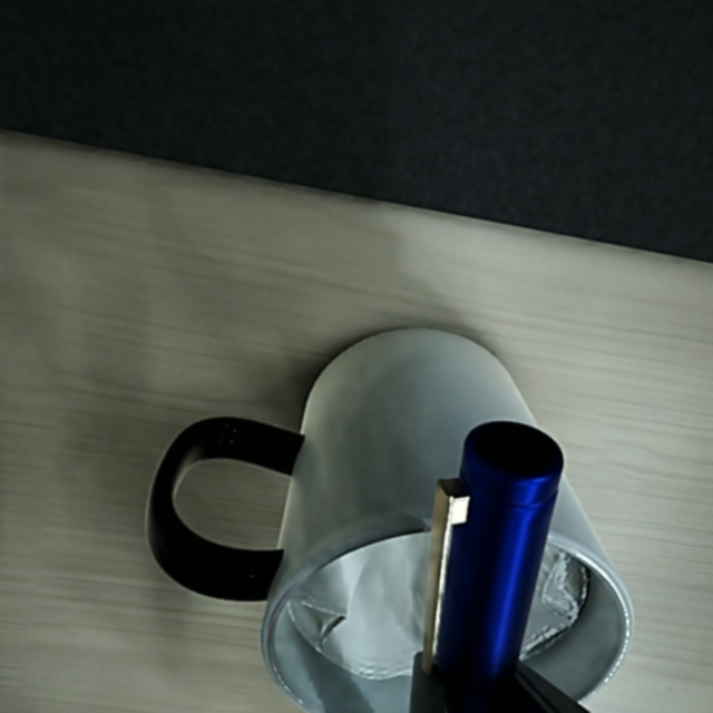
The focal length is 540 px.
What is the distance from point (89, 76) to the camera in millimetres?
138

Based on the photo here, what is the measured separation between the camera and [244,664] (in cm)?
27.5

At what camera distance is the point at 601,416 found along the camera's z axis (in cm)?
19.8

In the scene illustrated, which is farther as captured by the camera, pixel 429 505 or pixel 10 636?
pixel 10 636

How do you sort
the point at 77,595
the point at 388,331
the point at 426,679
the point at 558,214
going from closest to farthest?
1. the point at 426,679
2. the point at 558,214
3. the point at 388,331
4. the point at 77,595

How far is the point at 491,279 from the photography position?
171 mm

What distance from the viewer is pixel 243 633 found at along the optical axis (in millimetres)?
262

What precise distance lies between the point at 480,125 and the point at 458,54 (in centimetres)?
1.8

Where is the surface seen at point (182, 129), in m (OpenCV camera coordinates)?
(-0.047, -0.061, 0.145)

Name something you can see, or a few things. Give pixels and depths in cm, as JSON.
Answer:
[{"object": "white mug", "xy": [357, 462], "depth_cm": 12.2}]

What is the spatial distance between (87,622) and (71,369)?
0.145 m

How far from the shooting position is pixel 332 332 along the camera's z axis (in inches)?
7.11

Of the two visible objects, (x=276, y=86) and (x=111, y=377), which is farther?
(x=111, y=377)

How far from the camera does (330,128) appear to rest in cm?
14.4

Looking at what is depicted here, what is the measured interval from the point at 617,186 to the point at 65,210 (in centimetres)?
16.2

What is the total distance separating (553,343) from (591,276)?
0.025m

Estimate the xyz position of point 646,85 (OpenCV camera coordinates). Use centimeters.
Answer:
(7.5, -7.1, 13.9)

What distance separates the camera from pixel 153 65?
0.137 m
